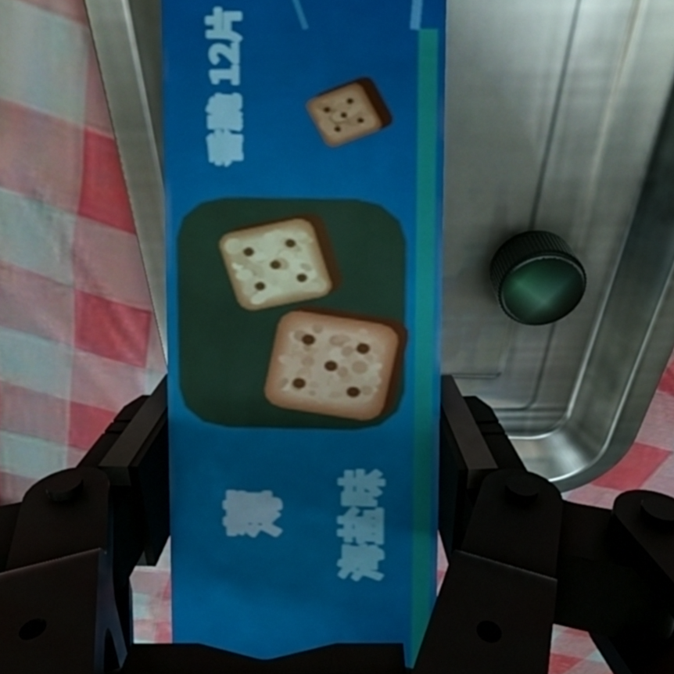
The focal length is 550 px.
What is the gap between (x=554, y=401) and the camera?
0.232 metres

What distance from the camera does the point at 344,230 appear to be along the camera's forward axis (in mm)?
102

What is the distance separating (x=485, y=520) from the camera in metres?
0.078

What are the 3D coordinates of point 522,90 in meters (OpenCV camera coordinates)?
(0.056, -0.074, 0.163)

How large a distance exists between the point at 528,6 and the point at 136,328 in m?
0.175

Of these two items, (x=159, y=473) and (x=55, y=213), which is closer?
(x=159, y=473)

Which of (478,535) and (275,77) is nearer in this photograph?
(478,535)

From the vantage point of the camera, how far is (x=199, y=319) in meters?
0.105

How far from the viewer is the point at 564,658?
36.1cm

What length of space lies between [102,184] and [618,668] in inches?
7.53

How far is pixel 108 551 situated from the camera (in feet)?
0.248

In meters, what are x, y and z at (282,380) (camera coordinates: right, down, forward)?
(-0.010, 0.008, 0.105)

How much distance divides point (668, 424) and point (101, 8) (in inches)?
10.31

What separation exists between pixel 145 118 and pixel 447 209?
0.320ft

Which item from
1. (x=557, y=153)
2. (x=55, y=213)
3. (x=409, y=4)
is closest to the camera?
(x=409, y=4)

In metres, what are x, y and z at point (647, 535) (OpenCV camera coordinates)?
(0.043, 0.027, 0.075)

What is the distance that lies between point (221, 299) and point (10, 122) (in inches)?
5.05

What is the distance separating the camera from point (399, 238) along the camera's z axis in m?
0.101

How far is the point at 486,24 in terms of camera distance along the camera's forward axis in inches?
6.06

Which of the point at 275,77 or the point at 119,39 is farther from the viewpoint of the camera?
the point at 119,39

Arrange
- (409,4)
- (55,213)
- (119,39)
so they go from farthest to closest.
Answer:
(55,213)
(119,39)
(409,4)

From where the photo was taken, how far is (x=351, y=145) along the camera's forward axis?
0.329 feet

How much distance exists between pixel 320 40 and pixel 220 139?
25 mm
